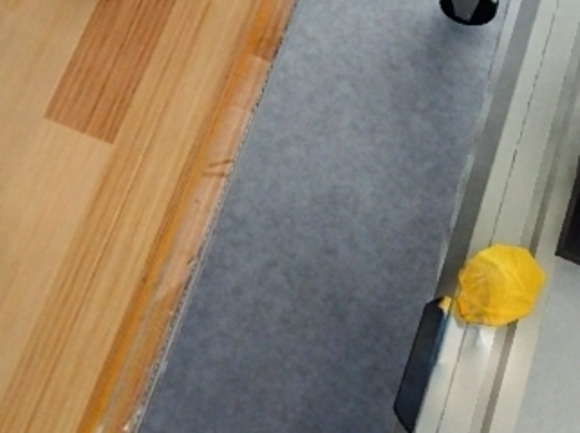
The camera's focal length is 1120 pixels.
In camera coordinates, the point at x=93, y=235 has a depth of forty-five centimetres.
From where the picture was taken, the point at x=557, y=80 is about fifty-two centimetres away.
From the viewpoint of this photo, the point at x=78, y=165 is forty-six centimetres away.
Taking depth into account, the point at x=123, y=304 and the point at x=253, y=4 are fifteen centimetres apart.
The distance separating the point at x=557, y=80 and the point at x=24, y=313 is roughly twenty-six centimetres.
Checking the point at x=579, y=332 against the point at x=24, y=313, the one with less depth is the point at x=24, y=313.
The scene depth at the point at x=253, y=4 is fifty centimetres.
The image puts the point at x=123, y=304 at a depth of forty-four centimetres.
